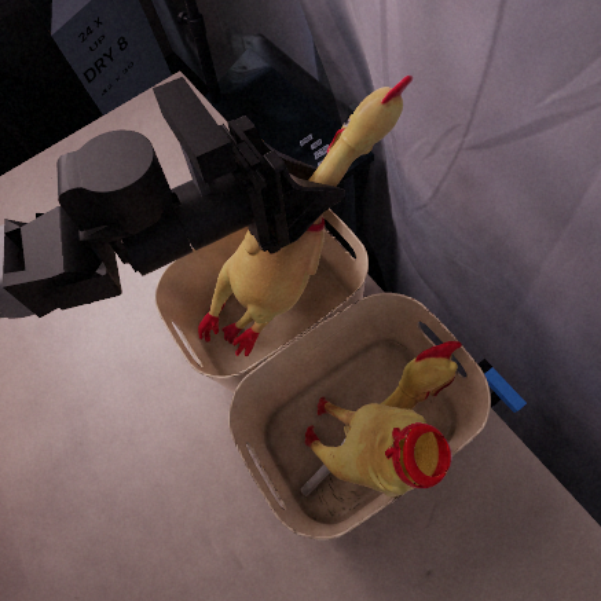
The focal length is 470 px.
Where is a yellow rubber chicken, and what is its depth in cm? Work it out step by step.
Pixel: (281, 290)
Edges: (231, 255), (298, 299)
Size in the image = sqrt((298 - 231)**2 + (299 - 255)**2) = 80 px
Physical size ~ 8.5 cm
Depth = focal length * physical size / size in the image = 470 * 8.5 / 80 = 49.9 cm
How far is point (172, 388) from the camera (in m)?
0.666
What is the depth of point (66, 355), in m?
0.720
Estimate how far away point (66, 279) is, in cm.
36.5
